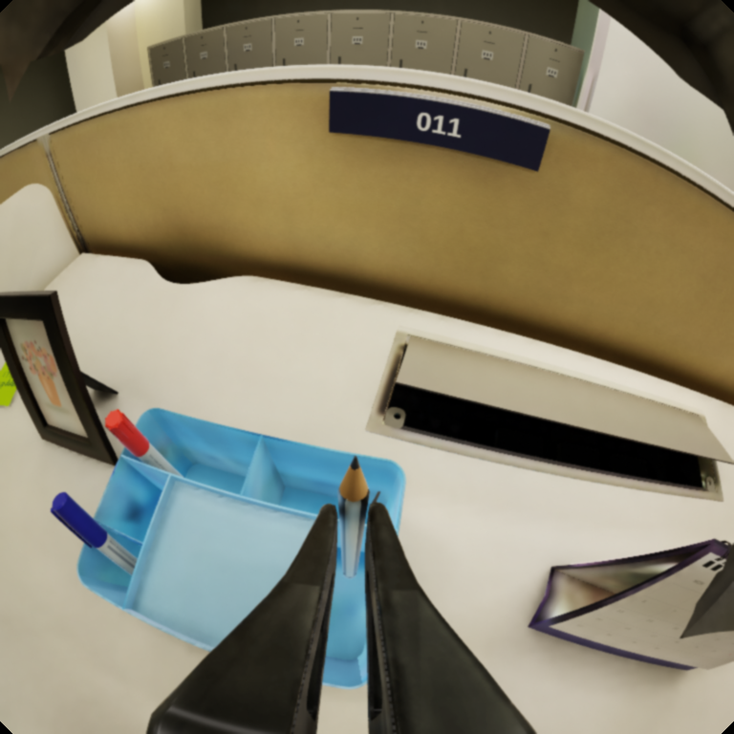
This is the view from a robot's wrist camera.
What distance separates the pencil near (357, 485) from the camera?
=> 77 mm
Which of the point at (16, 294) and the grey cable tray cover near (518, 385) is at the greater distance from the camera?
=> The grey cable tray cover near (518, 385)
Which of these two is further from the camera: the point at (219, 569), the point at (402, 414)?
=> The point at (402, 414)
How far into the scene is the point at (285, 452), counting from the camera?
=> 234 mm
